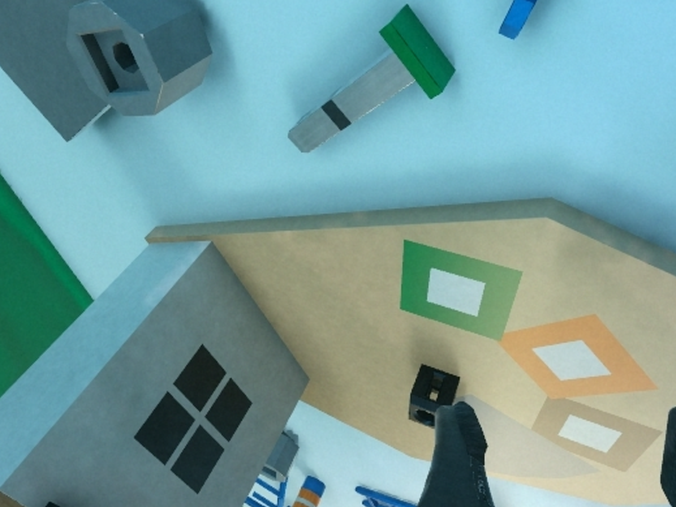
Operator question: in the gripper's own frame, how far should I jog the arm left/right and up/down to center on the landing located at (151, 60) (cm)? The gripper should go 11.7 cm left and 8.9 cm up.
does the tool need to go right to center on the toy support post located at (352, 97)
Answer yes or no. No.
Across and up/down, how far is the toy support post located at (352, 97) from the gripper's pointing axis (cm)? It's 5.3 cm left and 7.7 cm up.
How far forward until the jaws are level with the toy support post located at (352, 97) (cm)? Something like 6.9 cm.
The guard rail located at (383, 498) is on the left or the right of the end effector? Left, as far as I can tell.
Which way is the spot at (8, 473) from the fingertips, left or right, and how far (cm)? 17.6 cm left, roughly.
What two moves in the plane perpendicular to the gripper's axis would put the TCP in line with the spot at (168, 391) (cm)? The alignment correction needed for the spot at (168, 391) in the tool frame is 14.0 cm left and 5.5 cm down.
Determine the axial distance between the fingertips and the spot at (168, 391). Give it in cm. The spot at (168, 391): 10.5 cm.
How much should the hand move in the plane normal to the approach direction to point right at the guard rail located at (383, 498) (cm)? To line the gripper up with the guard rail located at (383, 498) in its own frame, it should move 3.0 cm left and 25.9 cm down.
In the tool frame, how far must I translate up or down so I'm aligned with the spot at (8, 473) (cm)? The gripper's vertical error to the spot at (8, 473), expressed in its own frame, is 5.4 cm down.
